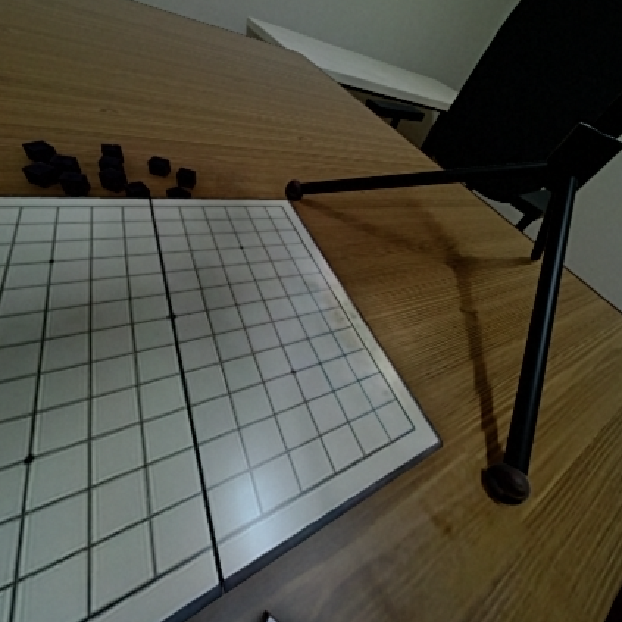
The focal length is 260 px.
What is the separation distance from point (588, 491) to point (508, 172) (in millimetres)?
191

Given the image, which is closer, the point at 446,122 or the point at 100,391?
the point at 100,391

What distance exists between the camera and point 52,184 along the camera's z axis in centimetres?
17.1

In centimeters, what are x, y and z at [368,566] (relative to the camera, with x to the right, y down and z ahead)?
(2.1, 9.2, 10.0)

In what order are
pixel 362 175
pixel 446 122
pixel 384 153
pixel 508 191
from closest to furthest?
pixel 362 175
pixel 384 153
pixel 508 191
pixel 446 122

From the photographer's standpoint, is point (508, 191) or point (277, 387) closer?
point (277, 387)

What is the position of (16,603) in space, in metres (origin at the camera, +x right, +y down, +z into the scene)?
(-0.069, 0.068, 0.069)

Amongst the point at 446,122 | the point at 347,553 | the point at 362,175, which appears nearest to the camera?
the point at 347,553

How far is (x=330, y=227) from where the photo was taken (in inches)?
8.88

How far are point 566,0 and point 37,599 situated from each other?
139.2 centimetres

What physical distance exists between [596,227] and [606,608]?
1902 millimetres

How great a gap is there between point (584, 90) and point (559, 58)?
127mm

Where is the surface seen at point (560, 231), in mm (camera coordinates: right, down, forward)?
(145, -47, 146)

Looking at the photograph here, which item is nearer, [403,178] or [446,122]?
[403,178]

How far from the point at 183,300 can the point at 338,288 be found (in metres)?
0.085

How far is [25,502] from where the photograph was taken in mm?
78

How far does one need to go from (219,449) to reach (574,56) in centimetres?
127.5

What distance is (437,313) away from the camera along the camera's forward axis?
194 mm

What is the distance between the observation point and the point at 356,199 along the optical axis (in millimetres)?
270

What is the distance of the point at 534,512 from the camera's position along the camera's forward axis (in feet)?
0.415

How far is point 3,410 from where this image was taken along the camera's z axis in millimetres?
88

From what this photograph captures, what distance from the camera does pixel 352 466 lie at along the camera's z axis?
0.104m

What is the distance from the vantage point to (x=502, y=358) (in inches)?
7.21
